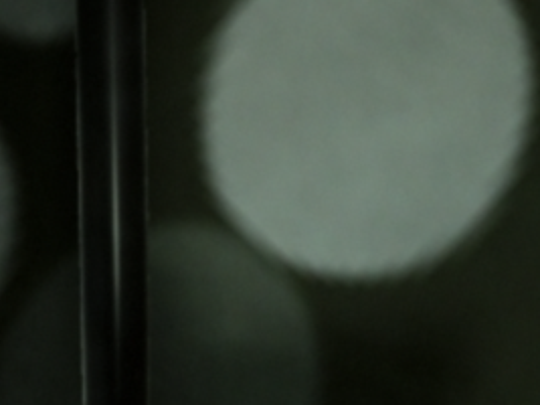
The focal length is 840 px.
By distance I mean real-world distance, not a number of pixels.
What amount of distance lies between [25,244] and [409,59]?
0.187ft

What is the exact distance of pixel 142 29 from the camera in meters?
0.07

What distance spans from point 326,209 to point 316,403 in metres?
0.03

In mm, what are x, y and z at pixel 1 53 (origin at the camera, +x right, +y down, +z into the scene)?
(-33, -18, 101)

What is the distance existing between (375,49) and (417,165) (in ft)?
0.06

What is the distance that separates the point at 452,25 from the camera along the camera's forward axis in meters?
0.12

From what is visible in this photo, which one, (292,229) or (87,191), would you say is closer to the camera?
(87,191)

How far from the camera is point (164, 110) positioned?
10.6 centimetres

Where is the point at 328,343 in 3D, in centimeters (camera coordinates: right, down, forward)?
(0.8, 2.0, 12.1)

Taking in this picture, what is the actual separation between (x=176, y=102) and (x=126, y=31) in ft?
0.13

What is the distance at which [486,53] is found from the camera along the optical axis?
119mm

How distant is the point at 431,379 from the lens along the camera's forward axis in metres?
0.12

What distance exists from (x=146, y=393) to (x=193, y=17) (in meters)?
0.05

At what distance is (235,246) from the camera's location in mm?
116

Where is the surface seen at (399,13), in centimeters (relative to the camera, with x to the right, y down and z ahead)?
(1.7, -2.5, 11.5)

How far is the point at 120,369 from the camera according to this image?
6.8cm

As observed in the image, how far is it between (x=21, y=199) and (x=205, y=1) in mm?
34

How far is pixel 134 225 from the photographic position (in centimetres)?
6.8

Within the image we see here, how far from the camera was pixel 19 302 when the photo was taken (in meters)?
0.11
